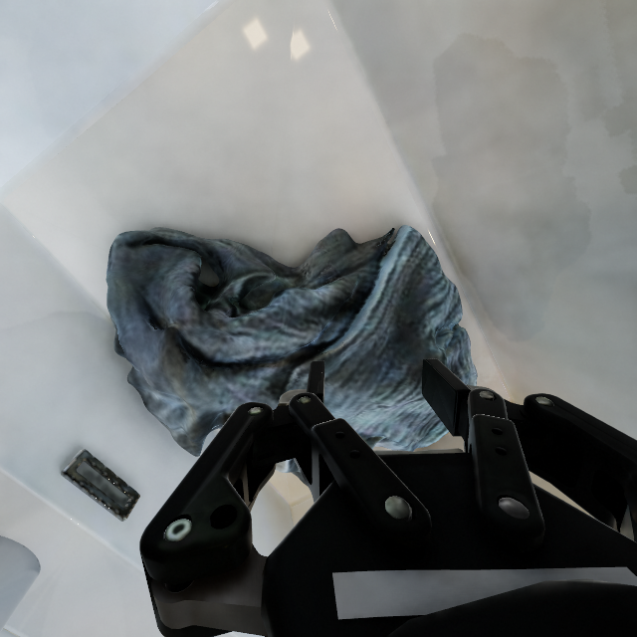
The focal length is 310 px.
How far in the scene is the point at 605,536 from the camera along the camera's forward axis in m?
0.066

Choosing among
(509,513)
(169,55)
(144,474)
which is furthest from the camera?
(144,474)

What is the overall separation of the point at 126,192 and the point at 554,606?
280 millimetres

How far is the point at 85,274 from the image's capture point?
0.802 feet

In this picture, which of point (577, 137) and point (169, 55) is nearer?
point (577, 137)

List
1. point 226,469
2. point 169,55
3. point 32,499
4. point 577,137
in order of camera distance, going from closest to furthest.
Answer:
1. point 226,469
2. point 577,137
3. point 32,499
4. point 169,55

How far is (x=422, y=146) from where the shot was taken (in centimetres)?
19.9

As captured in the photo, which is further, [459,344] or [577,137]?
[459,344]

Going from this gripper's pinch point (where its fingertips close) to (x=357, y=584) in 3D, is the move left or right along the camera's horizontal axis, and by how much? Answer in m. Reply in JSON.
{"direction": "left", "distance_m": 0.022}

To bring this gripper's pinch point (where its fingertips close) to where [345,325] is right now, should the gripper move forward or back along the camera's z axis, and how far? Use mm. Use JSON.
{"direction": "forward", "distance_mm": 30}

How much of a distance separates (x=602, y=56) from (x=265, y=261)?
20.2cm

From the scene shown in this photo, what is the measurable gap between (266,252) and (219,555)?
20.9 centimetres

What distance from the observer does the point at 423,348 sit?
0.652 feet

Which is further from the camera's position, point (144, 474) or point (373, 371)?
point (144, 474)

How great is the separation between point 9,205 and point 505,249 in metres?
0.347

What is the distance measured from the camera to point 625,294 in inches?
6.31

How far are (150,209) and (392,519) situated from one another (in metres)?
0.249

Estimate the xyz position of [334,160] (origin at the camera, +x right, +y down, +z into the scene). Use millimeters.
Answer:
(12, -112, 220)

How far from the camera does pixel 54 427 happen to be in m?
0.185

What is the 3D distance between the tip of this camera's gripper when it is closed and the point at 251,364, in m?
0.078

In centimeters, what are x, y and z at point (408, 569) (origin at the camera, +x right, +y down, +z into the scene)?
(1.8, 4.9, 6.0)

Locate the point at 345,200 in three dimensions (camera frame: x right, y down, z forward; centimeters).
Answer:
(2.0, -8.8, 23.0)

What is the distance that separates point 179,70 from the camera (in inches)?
7.74

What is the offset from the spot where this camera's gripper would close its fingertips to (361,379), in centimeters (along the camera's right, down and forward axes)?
(-0.1, 1.1, 3.1)

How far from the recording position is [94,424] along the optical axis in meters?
0.205

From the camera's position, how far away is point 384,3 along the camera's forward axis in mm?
162

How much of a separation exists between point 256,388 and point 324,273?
9.1cm
